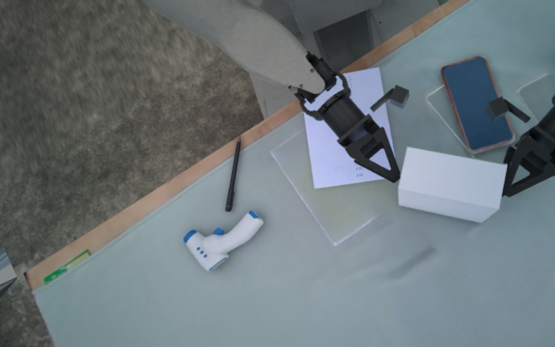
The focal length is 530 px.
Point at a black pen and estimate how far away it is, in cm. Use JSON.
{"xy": [228, 204], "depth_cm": 99.8}
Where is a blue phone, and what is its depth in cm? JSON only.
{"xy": [467, 106], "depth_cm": 93.3}
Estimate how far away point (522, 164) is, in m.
0.830
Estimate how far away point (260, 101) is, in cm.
133.9
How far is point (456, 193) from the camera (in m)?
0.752
